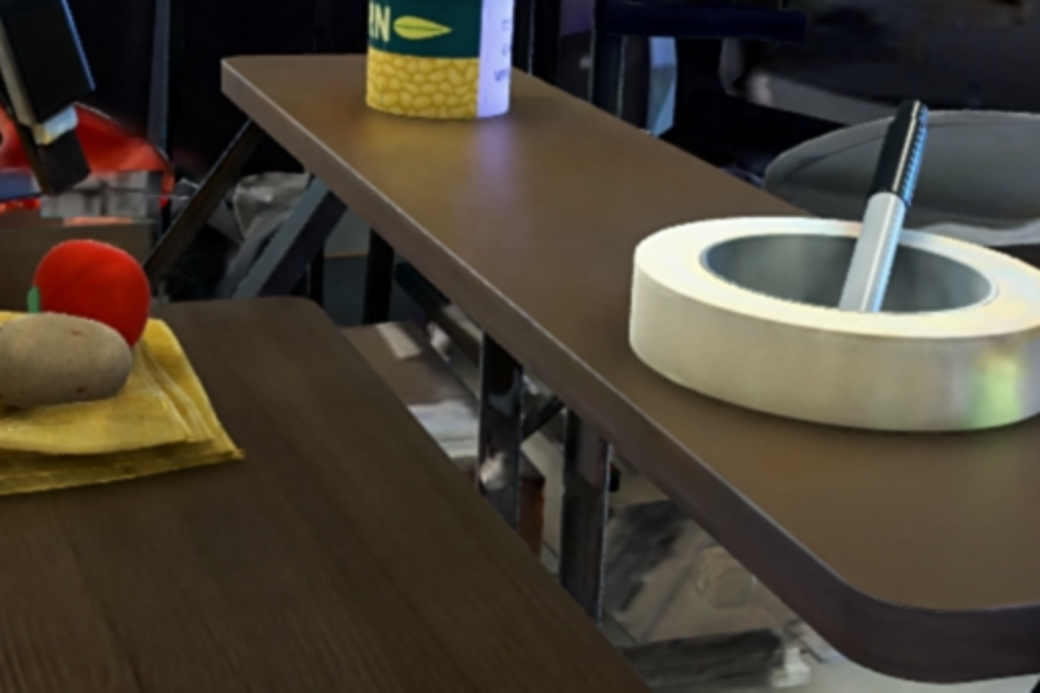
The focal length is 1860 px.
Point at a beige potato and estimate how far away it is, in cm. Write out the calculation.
Pixel: (7, 370)
Edge pixels: (47, 313), (55, 405)
Size in the image = sqrt((55 - 47)^2 + (405 - 313)^2) = 92 px
True size: about 3.7 cm
Depth = focal length * true size / size in the image = 1860 * 3.7 / 92 = 74.8 cm
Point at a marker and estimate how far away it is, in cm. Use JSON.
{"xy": [878, 249], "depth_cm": 51.2}
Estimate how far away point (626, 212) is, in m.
0.66
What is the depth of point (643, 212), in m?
0.66
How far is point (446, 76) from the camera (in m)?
0.80
